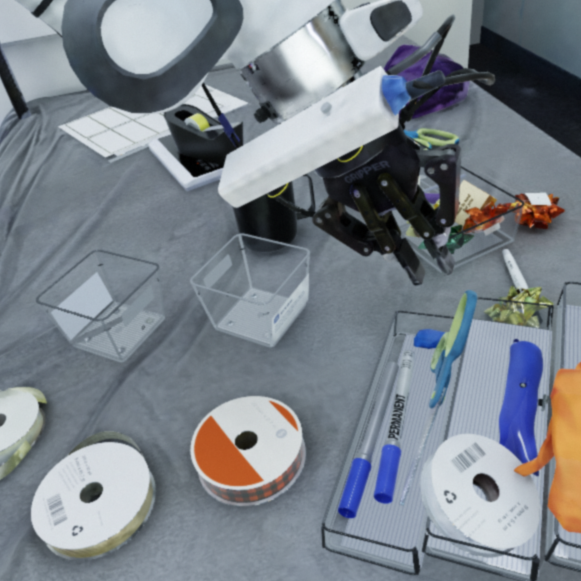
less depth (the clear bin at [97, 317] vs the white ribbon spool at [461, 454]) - The white ribbon spool.
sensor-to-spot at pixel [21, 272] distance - 82.1 cm.
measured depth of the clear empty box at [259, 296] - 71.0 cm.
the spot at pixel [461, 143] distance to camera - 95.7 cm.
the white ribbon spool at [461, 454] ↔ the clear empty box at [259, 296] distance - 35.0 cm.
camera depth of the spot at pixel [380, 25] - 40.7 cm.
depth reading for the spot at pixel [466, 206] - 75.3 cm.
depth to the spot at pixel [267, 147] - 38.9 cm.
